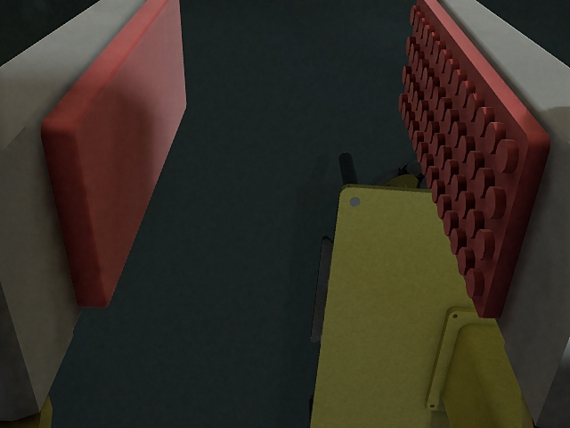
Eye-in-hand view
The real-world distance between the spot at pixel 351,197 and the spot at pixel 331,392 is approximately 315 mm.
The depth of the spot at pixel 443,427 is 895 mm.
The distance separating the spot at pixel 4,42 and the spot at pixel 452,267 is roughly 580 mm.
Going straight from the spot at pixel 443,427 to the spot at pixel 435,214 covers 364 mm.
